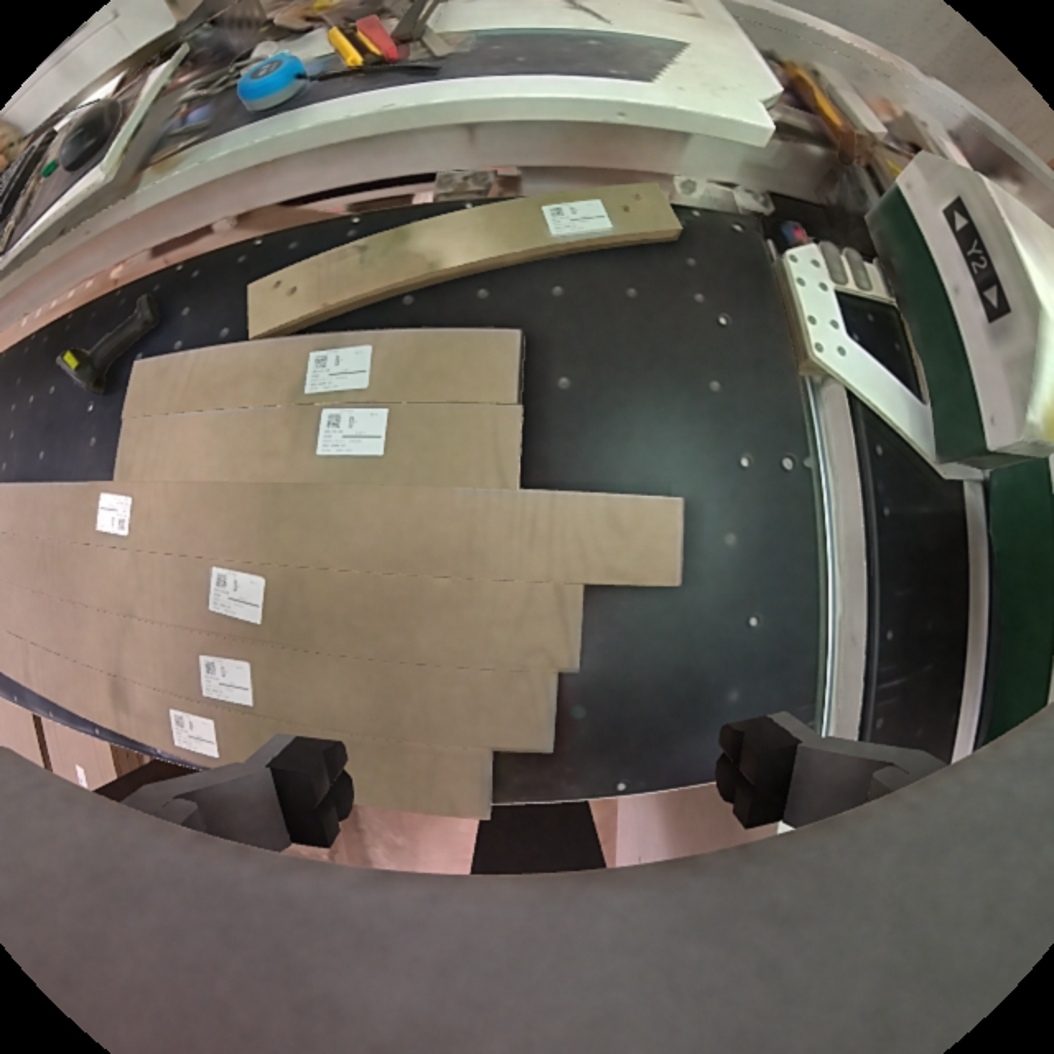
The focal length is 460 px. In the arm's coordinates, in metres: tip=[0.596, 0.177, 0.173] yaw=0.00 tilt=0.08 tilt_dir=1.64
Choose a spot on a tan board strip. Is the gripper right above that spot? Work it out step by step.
Tan board strip: at (521, 237)
Where the gripper would land: (526, 614)
Error right in the image: about 0.008 m
Error up in the image: about 0.341 m
Image right, in the arm's axes = (cos(yaw), sin(yaw)) = (cos(0.00), sin(0.00)) = (1.000, 0.000)
Image up, in the arm's axes = (-sin(yaw), cos(yaw)) = (0.000, 1.000)
Move = error right * image right + error up * image up = 0.008 * (1.000, 0.000) + 0.341 * (0.000, 1.000) = (0.008, 0.341) m
Target = tip + move = (0.596, 0.177) + (0.008, 0.341) = (0.604, 0.518) m
Distance to move = sqrt(0.008^2 + 0.341^2) = 0.341 m
Lined up (within 0.02 m)? 0.341 >= 0.02, so no
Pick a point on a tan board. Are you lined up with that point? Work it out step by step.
Tan board: at (430, 453)
Where the gripper would land: (526, 614)
Error right in the image: about -0.072 m
Error up in the image: about 0.130 m
Image right, in the arm's axes = (cos(yaw), sin(yaw)) = (cos(0.00), sin(0.00)) = (1.000, 0.000)
Image up, in the arm's axes = (-sin(yaw), cos(yaw)) = (0.000, 1.000)
Move = error right * image right + error up * image up = -0.072 * (1.000, 0.000) + 0.130 * (0.000, 1.000) = (-0.072, 0.130) m
Target = tip + move = (0.596, 0.177) + (-0.072, 0.130) = (0.524, 0.307) m
Distance to move = sqrt((-0.072)^2 + 0.130^2) = 0.149 m
Lined up (within 0.02 m)? 0.149 >= 0.02, so no
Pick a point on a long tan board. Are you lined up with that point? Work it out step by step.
Long tan board: at (280, 682)
Where the gripper would land: (526, 614)
Error right in the image: about -0.215 m
Error up in the image: about -0.060 m
Image right, in the arm's axes = (cos(yaw), sin(yaw)) = (cos(0.00), sin(0.00)) = (1.000, 0.000)
Image up, in the arm's axes = (-sin(yaw), cos(yaw)) = (0.000, 1.000)
Move = error right * image right + error up * image up = -0.215 * (1.000, 0.000) + (-0.060) * (0.000, 1.000) = (-0.215, -0.060) m
Target = tip + move = (0.596, 0.177) + (-0.215, -0.060) = (0.381, 0.117) m
Distance to move = sqrt((-0.215)^2 + (-0.060)^2) = 0.223 m
Lined up (within 0.02 m)? 0.223 >= 0.02, so no
